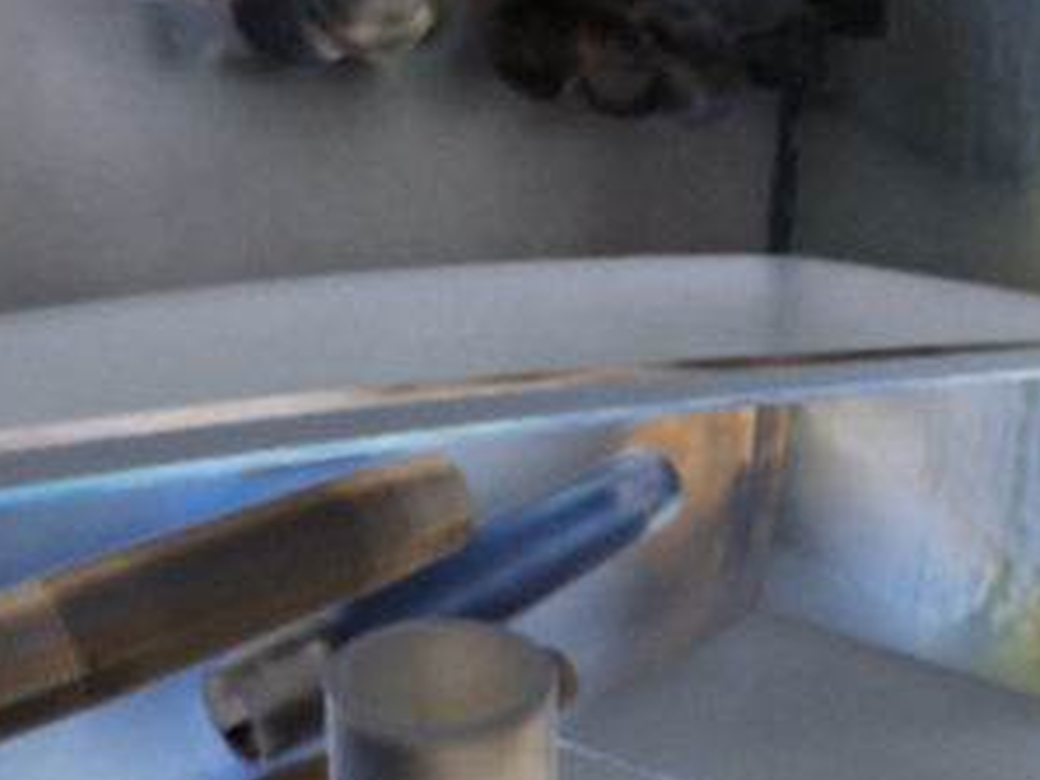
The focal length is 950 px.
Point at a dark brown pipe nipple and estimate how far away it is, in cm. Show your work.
Pixel: (278, 564)
Opposite edges: (185, 525), (231, 649)
Apparent size = √((231 − 185)² + (649 − 525)²) = 132 px
Real size ≈ 2.2 cm
Depth = focal length × real size ÷ apparent size = 950 × 2.2 ÷ 132 = 15.8 cm
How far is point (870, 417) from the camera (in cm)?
31.0
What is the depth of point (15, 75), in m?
0.12
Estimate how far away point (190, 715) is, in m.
0.18
